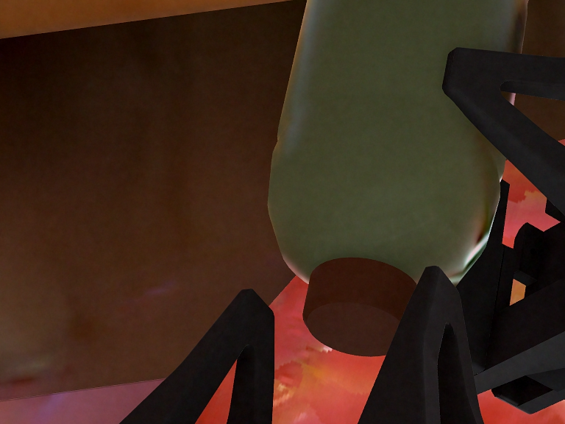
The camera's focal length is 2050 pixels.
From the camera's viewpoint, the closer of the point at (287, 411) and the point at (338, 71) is the point at (338, 71).
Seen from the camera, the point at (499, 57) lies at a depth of 22.0 inches.
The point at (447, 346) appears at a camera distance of 20.6 inches.
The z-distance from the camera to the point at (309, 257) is 21.6 inches.
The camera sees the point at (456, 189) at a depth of 21.2 inches.
